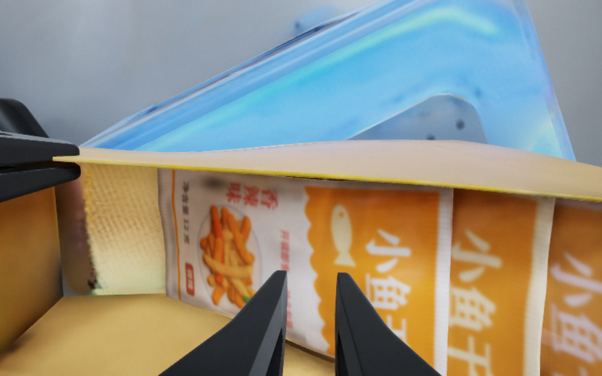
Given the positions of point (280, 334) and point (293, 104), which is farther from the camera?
point (293, 104)

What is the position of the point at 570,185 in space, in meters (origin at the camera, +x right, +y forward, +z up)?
(0.060, 0.095, 0.001)

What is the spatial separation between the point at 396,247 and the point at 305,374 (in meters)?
0.05

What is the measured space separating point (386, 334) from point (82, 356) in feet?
0.38

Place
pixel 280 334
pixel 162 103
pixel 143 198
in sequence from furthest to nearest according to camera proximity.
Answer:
pixel 162 103, pixel 143 198, pixel 280 334

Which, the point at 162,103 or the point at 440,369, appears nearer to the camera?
the point at 440,369

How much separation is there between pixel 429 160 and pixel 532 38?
12.3 centimetres

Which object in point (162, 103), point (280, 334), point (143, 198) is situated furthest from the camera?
point (162, 103)

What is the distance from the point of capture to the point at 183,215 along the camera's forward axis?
17.5 cm

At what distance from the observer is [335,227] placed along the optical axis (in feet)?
0.42

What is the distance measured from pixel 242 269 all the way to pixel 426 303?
6.5 centimetres

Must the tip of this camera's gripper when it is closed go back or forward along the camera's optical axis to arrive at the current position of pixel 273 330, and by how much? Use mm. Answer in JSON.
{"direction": "back", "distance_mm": 30}

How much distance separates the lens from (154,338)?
15.6 centimetres

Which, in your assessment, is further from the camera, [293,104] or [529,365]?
[293,104]

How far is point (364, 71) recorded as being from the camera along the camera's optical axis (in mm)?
190

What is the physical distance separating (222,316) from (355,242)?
74mm

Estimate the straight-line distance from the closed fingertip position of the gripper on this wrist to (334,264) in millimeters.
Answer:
17

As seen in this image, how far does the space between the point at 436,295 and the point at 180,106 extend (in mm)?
127

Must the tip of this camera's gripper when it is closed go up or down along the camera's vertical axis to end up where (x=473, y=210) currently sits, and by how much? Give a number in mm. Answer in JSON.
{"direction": "up", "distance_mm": 21}

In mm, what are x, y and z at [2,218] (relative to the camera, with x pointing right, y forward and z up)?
(-100, 145, -10)

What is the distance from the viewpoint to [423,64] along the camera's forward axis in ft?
0.64

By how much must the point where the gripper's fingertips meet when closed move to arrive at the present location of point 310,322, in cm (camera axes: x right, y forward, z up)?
(0.0, 2.4, -1.6)

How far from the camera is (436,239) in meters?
0.12

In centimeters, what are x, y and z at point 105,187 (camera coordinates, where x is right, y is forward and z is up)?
(-8.3, 18.2, 0.0)

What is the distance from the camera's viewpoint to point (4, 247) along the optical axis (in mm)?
146

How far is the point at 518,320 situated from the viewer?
4.49 inches

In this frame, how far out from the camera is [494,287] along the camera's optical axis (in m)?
0.12
